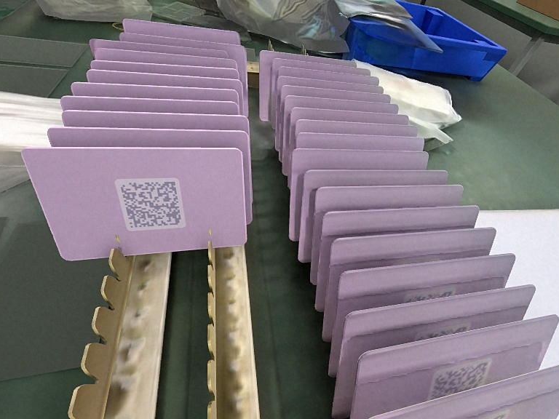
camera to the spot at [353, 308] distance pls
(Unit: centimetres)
9.7 centimeters.
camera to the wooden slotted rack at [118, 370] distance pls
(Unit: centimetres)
12.3 centimeters.
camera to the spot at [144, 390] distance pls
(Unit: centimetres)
11.9 centimeters.
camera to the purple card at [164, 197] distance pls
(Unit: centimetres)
13.1 centimeters.
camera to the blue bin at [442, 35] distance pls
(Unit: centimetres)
53.3 centimeters.
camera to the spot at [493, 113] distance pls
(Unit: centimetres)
38.0 centimeters.
